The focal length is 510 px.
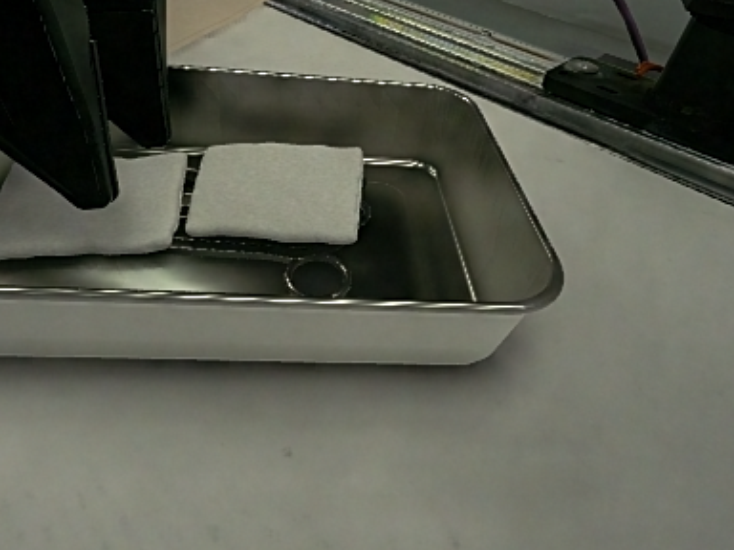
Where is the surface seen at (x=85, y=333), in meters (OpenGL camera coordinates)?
(-0.086, -0.017, -0.153)

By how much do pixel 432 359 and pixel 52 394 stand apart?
0.124 meters

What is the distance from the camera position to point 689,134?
1.101ft

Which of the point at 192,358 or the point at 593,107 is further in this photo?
the point at 593,107

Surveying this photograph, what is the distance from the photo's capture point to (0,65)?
0.136 meters

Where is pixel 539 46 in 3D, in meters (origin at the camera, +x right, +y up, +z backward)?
(0.156, 0.209, -0.450)

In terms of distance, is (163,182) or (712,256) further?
(712,256)

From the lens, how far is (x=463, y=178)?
0.243 m

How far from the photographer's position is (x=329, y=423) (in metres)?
0.166

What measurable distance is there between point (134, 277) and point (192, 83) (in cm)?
11.1

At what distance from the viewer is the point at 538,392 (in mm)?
184

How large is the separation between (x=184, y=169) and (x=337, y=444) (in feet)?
0.435

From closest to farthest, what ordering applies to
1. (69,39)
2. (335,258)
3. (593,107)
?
(69,39), (335,258), (593,107)

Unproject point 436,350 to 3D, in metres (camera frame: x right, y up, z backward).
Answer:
(0.023, -0.024, -0.173)

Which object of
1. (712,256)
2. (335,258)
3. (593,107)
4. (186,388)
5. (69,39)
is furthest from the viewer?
(593,107)

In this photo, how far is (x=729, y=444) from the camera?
180 mm

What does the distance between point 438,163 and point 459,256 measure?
0.070 meters

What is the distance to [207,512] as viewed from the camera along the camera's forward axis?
0.142 meters

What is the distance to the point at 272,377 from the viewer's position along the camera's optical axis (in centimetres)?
17.5

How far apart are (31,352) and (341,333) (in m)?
0.100

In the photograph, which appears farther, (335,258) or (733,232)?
(733,232)

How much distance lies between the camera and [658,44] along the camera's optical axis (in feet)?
1.610

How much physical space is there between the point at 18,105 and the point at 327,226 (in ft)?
0.356
